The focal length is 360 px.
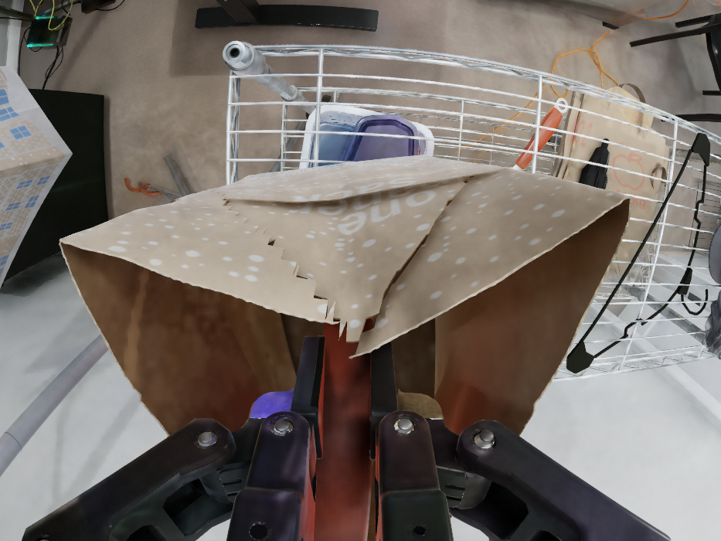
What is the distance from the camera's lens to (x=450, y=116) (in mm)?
1255

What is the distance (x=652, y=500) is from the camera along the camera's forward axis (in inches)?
13.02

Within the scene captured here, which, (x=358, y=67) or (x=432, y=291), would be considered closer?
(x=432, y=291)

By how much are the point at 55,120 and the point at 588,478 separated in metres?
1.704

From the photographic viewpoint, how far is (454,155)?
1308 mm

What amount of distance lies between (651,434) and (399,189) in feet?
2.129

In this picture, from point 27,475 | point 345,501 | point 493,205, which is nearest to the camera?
point 345,501

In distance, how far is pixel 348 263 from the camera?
12.7cm

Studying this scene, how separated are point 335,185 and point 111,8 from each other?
1.673 meters

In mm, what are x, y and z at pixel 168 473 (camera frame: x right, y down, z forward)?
(-40, 43, 61)

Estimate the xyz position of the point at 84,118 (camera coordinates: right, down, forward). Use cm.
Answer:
(-108.0, -58.8, 105.3)

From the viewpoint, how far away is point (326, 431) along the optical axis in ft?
0.326

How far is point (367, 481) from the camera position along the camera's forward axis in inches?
3.75

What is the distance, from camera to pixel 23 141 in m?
0.263

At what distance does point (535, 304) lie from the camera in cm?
12.5

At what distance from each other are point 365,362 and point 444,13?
4.747 ft
